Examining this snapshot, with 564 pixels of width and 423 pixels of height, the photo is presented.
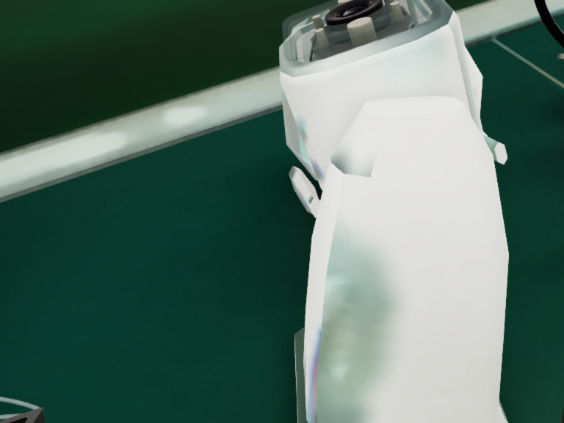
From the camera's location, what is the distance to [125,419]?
0.889ft

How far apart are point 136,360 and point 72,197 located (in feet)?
0.40

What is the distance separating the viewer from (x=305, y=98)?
21.4 cm

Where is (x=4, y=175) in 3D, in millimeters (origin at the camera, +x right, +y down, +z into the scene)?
(-162, -21, 381)

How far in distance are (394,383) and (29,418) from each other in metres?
0.13

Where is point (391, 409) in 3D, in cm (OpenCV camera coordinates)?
(3.8, 6.8, 22.2)

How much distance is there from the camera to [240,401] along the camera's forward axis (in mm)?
274

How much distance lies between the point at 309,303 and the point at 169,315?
10.6 cm

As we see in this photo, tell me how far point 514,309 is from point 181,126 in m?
0.23

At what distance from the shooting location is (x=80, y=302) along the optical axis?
0.32 meters

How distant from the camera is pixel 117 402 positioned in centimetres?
27.7

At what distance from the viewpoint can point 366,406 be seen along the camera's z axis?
222 millimetres

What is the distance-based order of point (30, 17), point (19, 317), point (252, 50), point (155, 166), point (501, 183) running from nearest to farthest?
point (19, 317), point (501, 183), point (155, 166), point (252, 50), point (30, 17)

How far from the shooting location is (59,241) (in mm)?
347

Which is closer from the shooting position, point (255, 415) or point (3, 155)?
point (255, 415)

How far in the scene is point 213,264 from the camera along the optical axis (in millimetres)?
331

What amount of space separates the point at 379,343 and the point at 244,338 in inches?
3.92

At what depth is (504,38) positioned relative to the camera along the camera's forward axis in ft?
1.57

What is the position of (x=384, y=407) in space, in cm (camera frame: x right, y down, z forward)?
(3.5, 6.8, 22.2)

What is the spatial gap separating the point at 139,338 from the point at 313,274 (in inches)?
4.79

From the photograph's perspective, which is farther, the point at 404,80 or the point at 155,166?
the point at 155,166

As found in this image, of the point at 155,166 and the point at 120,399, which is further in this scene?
the point at 155,166

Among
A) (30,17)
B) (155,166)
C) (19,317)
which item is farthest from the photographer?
(30,17)
